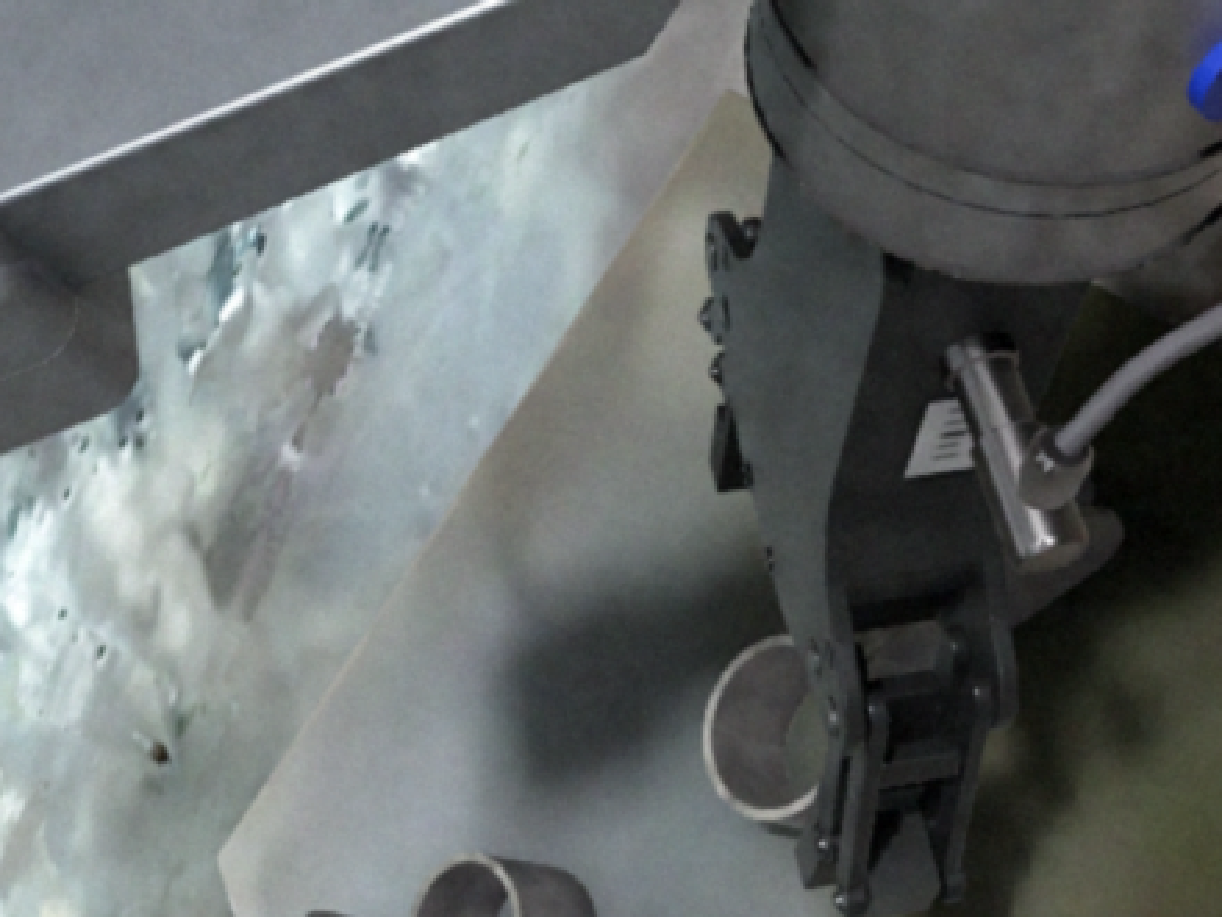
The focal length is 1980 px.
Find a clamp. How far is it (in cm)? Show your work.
Position in the image: (756, 732)
Edges: (753, 644), (763, 819)
Size in the image = √((763 − 753)² + (819 − 644)²) = 175 px
Physical size ≈ 3.5 cm
Distance = focal length × physical size / size in the image = 1980 × 3.5 / 175 = 39.6 cm
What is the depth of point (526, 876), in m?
0.437
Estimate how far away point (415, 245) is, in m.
0.554
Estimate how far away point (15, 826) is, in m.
0.637
